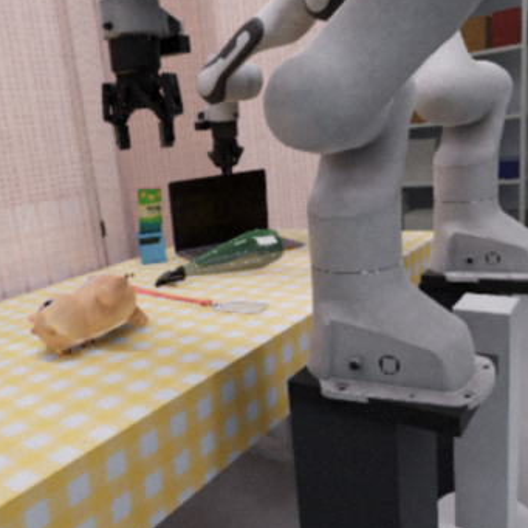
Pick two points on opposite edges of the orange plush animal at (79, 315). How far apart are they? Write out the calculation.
Physical size: about 18.0 cm
Opposite edges: (36, 334), (134, 293)
Size in pixels = sqrt((134 - 36)^2 + (334 - 293)^2) = 106 px
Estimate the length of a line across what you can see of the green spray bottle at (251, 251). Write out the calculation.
Physical size: about 19.9 cm
Opposite edges: (204, 275), (280, 237)
Size in pixels = sqrt((280 - 204)^2 + (275 - 237)^2) = 85 px
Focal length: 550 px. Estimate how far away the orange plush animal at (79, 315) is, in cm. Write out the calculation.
Distance from the camera = focal length * physical size / size in pixels = 550 * 18.0 / 106 = 93.4 cm
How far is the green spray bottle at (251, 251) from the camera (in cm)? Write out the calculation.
Distance from the camera = focal length * physical size / size in pixels = 550 * 19.9 / 85 = 128.8 cm
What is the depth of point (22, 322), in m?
1.128
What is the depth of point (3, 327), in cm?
111.2
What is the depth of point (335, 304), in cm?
65.4
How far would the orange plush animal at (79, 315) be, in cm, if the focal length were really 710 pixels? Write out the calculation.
Distance from the camera = focal length * physical size / size in pixels = 710 * 18.0 / 106 = 120.6 cm
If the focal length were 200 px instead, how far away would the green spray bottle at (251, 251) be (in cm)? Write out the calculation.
Distance from the camera = focal length * physical size / size in pixels = 200 * 19.9 / 85 = 46.8 cm
